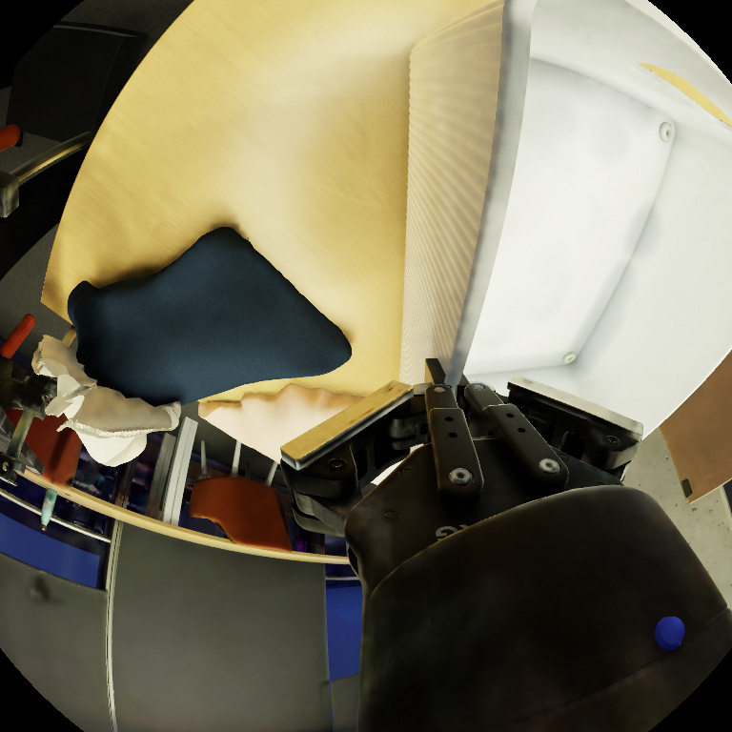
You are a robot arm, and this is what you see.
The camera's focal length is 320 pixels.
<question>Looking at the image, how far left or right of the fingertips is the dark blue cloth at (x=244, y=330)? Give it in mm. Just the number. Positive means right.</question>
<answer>-149</answer>
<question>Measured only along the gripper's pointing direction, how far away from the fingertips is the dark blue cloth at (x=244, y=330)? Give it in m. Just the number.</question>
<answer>0.092</answer>
